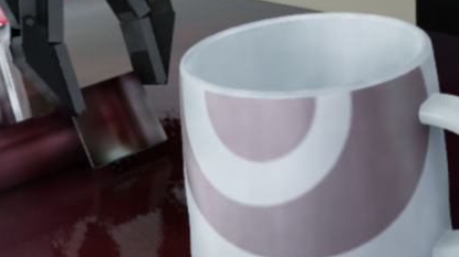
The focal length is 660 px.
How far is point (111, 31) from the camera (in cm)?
66.0
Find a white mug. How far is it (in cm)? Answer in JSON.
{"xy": [305, 193], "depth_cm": 19.8}
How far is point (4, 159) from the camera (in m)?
0.364
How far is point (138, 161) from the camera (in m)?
0.376
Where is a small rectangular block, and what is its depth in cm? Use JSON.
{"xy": [124, 131], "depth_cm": 36.9}
